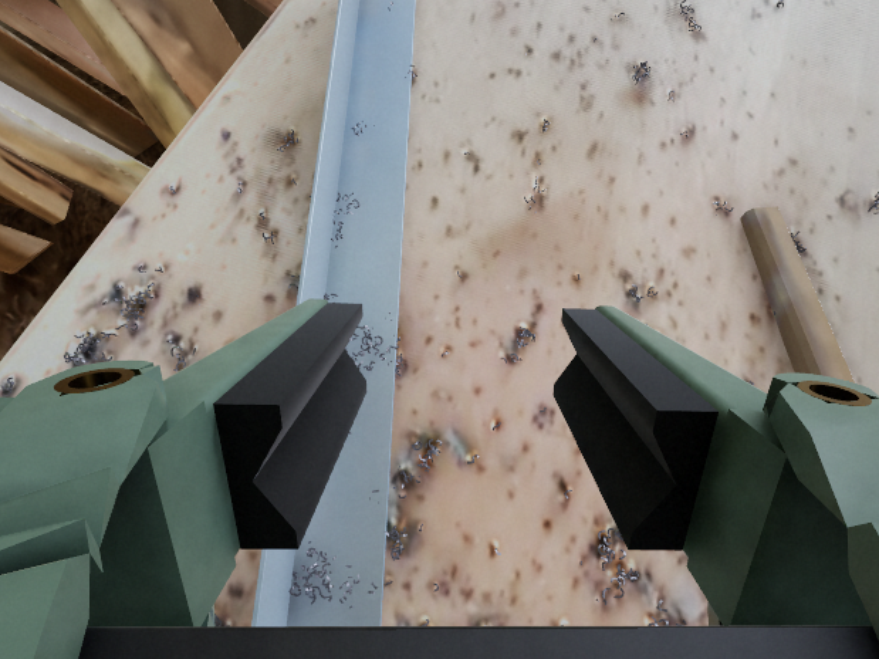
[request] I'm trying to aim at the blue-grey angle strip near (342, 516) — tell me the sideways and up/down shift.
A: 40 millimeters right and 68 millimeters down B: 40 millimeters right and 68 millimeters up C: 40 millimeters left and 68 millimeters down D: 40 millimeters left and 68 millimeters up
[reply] C
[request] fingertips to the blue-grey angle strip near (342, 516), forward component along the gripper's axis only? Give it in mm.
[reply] 24 millimeters
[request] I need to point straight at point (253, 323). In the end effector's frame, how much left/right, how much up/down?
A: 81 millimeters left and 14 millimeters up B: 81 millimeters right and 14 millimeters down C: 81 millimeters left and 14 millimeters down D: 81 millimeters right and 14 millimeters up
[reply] C
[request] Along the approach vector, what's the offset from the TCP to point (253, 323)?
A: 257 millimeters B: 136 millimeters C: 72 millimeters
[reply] C
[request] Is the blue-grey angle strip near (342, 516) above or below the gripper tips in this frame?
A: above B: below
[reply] B
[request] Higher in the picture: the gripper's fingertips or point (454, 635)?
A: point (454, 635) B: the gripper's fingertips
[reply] B
